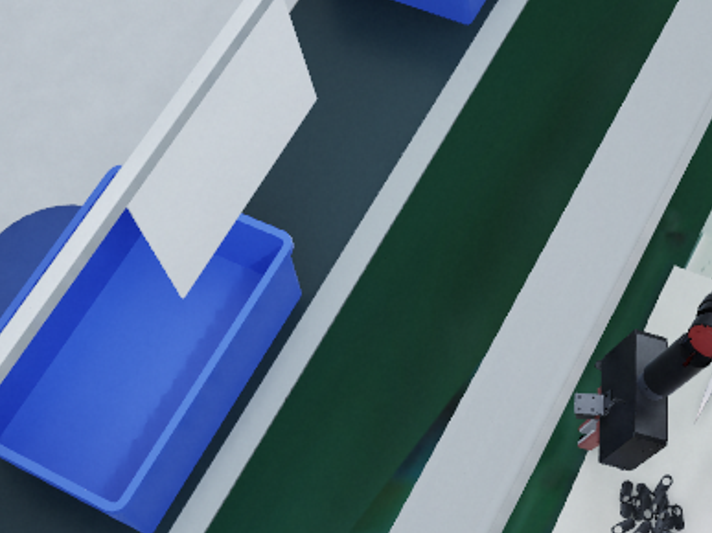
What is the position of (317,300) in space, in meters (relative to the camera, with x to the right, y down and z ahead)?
(-0.053, 0.047, 1.893)

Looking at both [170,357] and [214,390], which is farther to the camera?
[170,357]

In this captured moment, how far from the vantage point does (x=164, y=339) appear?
1.900 m

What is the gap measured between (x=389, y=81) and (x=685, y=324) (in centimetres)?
59.5

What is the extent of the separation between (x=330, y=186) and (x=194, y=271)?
501 mm

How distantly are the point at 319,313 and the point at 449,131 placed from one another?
34.6 centimetres

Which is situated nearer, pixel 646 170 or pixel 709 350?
pixel 646 170

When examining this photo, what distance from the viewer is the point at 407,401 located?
1.801 meters

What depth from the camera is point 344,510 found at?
68.65 inches

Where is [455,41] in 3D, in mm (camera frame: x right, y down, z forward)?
(153, -347, 2073)

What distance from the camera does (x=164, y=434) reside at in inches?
66.04

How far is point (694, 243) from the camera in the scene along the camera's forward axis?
1.840 metres

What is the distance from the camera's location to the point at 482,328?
183.4 cm

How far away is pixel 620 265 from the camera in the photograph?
0.707 metres

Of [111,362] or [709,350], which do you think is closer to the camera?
[709,350]

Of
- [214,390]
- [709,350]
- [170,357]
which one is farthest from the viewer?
[170,357]

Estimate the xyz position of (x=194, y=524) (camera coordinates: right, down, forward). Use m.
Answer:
(-0.207, 0.331, 1.765)

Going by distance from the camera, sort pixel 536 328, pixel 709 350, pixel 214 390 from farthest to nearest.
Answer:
pixel 214 390
pixel 709 350
pixel 536 328

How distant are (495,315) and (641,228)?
1.128 metres

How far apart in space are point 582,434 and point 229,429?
46.6 centimetres

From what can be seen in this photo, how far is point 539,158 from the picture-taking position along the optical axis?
6.395ft

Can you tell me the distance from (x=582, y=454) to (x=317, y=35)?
80.3 cm

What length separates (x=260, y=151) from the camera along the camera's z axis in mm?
1548
